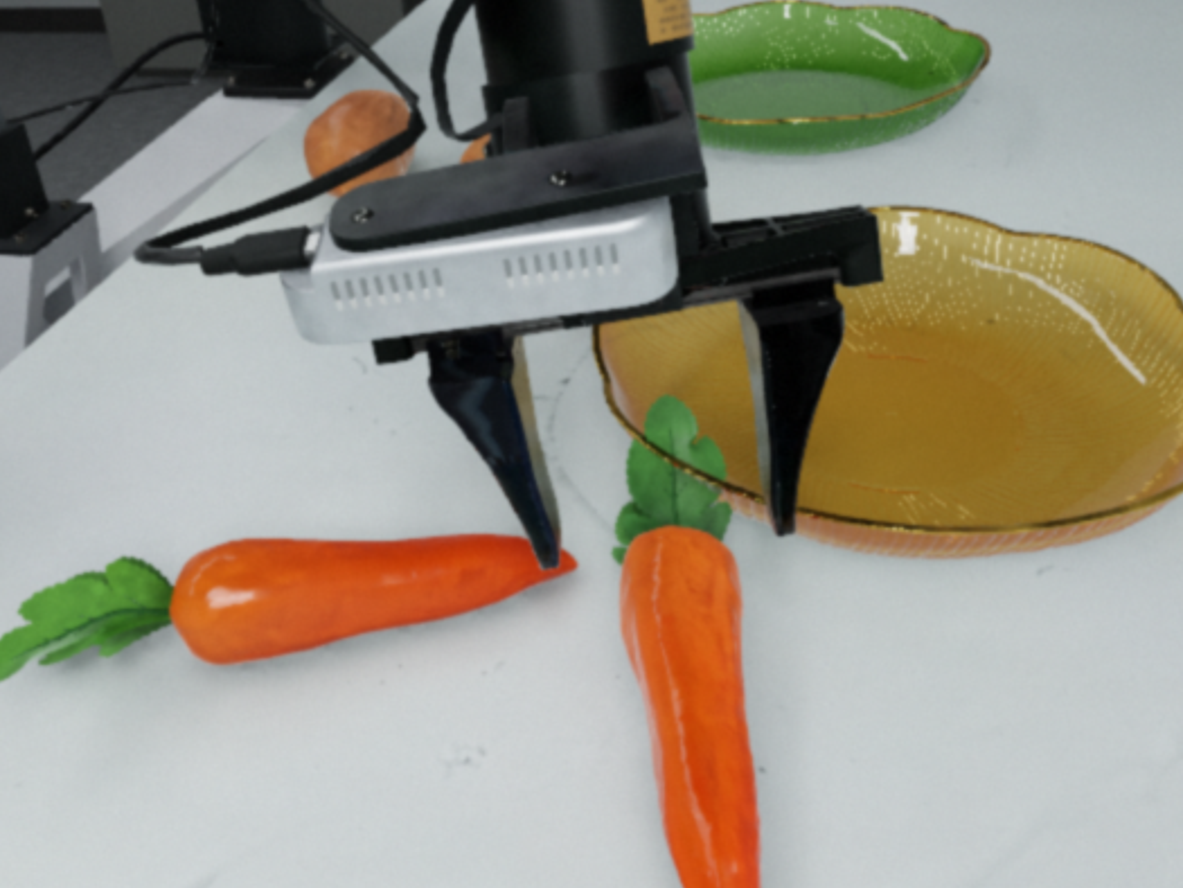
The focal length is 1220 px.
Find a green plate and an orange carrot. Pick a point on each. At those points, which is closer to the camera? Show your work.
Green plate: pixel (737, 59), depth ≈ 89.5 cm
Orange carrot: pixel (683, 618), depth ≈ 37.7 cm
Depths: 37.7 < 89.5
Closer: orange carrot
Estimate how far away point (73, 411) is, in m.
0.572
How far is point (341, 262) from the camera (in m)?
0.265
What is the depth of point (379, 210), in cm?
27.1
